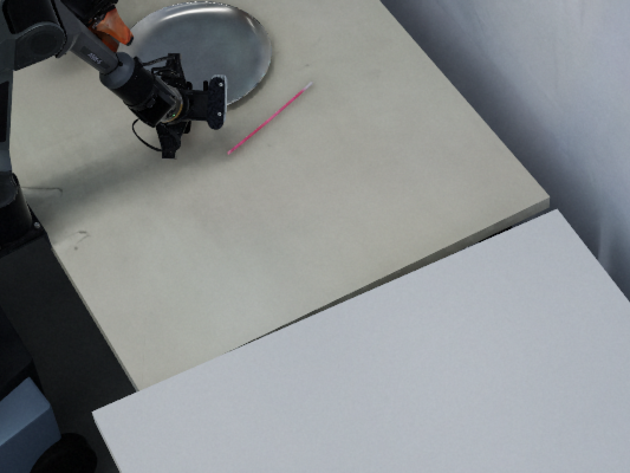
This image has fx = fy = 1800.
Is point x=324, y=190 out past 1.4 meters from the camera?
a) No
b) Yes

b)

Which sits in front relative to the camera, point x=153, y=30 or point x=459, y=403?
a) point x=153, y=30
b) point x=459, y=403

b)

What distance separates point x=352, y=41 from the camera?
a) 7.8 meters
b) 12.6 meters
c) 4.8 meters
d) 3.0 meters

d)

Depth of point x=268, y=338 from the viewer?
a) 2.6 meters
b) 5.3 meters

a)

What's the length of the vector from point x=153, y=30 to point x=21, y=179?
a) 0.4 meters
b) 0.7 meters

a)

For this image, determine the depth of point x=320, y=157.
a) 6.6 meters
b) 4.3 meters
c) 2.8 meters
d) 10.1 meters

c)

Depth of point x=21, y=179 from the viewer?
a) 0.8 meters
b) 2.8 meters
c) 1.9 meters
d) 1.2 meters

b)

